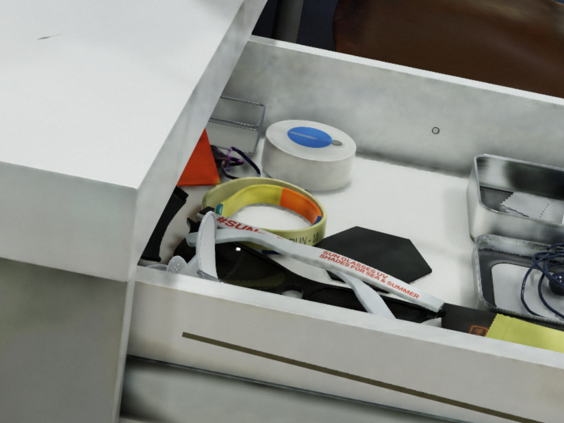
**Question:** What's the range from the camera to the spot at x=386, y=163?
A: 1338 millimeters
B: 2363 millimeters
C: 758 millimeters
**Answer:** C

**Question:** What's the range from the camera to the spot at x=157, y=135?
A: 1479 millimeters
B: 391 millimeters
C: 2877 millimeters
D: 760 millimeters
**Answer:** B

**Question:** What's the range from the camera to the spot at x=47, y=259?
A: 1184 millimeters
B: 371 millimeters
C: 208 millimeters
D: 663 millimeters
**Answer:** B

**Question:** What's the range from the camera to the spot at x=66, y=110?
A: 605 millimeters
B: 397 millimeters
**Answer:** B

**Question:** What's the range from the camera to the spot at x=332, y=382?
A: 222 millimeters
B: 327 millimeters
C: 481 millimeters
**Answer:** C

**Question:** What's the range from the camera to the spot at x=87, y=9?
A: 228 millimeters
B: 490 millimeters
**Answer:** B

